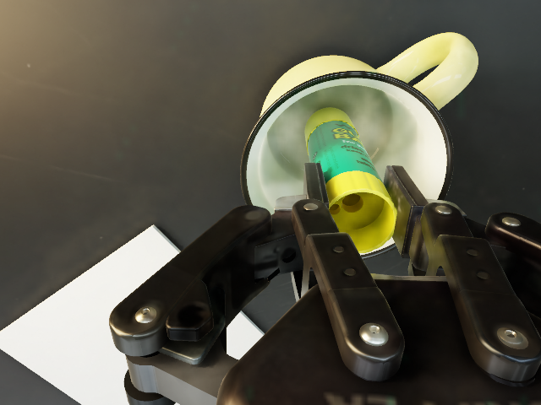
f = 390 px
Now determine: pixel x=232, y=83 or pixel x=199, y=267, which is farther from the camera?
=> Pixel x=232, y=83
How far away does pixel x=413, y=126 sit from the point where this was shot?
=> Approximately 19.7 cm
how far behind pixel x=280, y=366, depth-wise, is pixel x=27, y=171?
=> Approximately 20.3 cm
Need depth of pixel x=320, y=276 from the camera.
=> Approximately 9.1 cm
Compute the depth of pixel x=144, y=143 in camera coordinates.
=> Approximately 26.6 cm
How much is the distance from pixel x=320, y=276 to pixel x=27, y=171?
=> Approximately 26.7 cm
